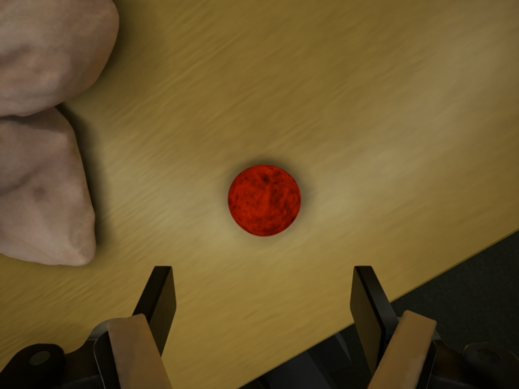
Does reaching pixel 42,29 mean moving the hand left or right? left
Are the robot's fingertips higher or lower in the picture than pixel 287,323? higher
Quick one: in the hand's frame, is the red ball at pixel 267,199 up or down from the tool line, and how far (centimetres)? up by 1.2 centimetres
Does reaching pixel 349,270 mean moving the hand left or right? right
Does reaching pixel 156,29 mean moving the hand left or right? left
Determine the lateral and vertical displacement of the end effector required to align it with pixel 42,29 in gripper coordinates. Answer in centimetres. left by 9.2 centimetres and up by 9.8 centimetres
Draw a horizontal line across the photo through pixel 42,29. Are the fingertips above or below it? below
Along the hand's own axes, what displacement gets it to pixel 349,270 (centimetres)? right by 6.2 centimetres, down by 5.7 centimetres and forward by 8.9 centimetres
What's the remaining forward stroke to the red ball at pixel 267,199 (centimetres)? ~5.4 centimetres
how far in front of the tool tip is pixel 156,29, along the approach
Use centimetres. ~8.7 centimetres
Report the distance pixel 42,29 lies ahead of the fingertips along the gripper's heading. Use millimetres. ~35 millimetres
